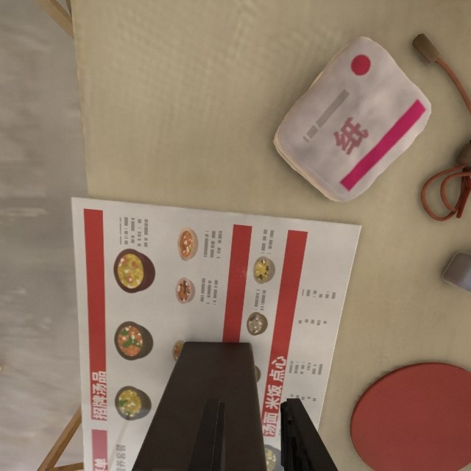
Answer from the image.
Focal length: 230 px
- Quick check: the spot at pixel 170,162 or the red cable at 462,157, which is closer to the claw?
- The spot at pixel 170,162 sits closer.
- The spot at pixel 154,37: lateral and vertical shift needed to align the TCP? (in meters)
- Approximately 0.083 metres to the left and 0.287 metres up.
- Is the target, the spot at pixel 87,365, left or right of where the fingers are?
- left
